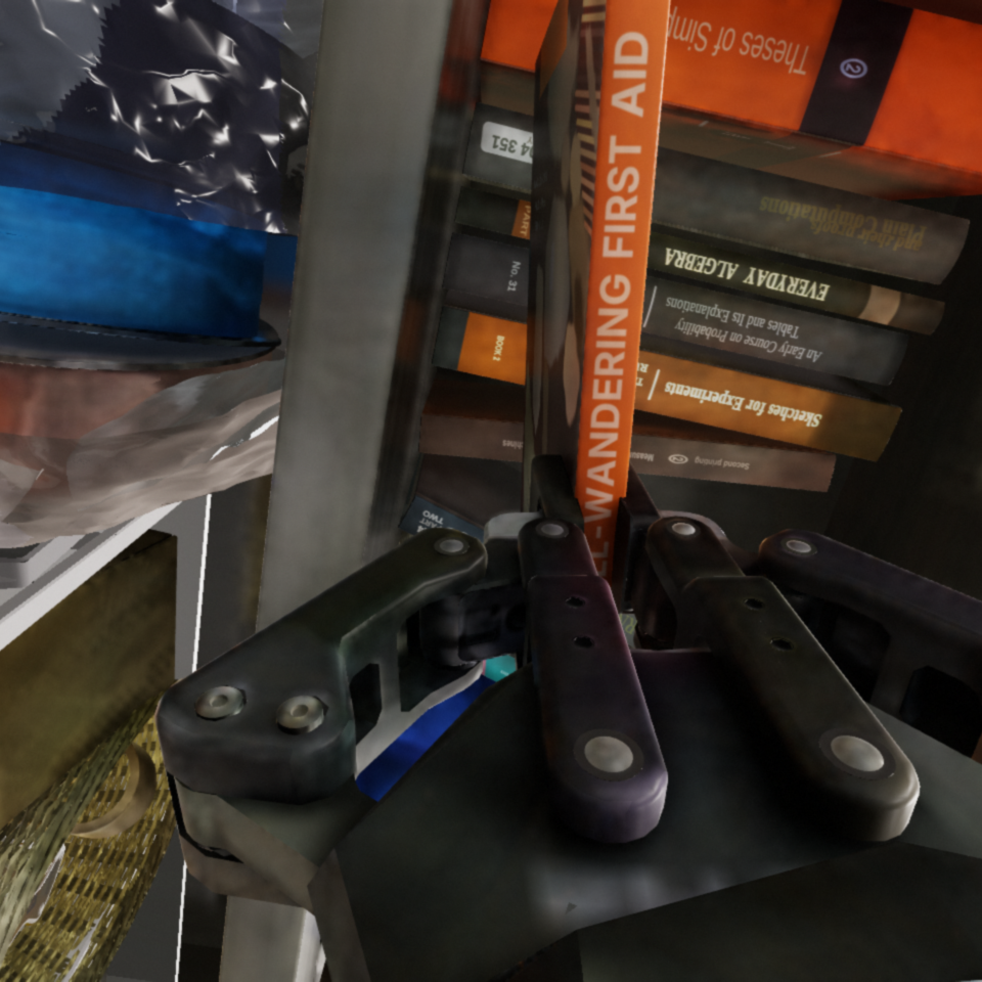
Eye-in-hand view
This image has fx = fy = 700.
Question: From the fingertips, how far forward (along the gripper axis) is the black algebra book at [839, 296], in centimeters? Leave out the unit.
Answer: 18.8

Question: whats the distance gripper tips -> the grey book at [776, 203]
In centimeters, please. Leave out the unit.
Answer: 22.6

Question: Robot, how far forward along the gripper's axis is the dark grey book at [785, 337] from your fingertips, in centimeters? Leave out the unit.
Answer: 19.6

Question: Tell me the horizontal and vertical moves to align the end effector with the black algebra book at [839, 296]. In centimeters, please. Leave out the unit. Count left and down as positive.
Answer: [-15.3, -1.7]

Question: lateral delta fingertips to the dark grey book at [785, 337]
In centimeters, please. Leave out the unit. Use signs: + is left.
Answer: -13.4

